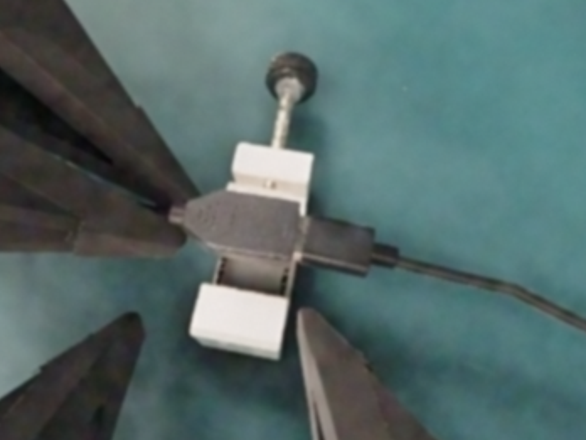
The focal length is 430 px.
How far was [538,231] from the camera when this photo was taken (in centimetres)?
15.8

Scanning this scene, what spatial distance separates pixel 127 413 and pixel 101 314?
0.03 meters

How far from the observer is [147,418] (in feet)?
0.41

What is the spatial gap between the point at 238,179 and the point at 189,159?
31 millimetres

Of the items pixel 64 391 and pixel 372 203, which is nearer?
pixel 64 391

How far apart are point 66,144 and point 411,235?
0.11 m

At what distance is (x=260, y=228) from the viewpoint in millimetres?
113

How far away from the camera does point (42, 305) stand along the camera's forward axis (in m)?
0.14

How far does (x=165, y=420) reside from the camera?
0.411 ft

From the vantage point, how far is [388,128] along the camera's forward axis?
17.4 cm

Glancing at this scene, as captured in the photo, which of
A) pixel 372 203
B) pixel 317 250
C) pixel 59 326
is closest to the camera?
pixel 317 250

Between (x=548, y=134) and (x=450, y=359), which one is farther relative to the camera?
(x=548, y=134)

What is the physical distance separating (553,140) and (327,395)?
0.15 metres

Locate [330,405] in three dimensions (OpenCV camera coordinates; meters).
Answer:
(0.007, 0.035, 0.080)

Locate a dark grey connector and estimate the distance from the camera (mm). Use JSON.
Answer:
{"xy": [209, 226], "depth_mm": 112}

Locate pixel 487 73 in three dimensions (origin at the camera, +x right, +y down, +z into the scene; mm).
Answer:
(80, -60, 188)

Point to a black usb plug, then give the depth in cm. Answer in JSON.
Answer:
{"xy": [342, 236], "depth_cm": 11.5}

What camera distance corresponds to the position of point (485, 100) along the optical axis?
0.597 ft

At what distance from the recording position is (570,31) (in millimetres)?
200
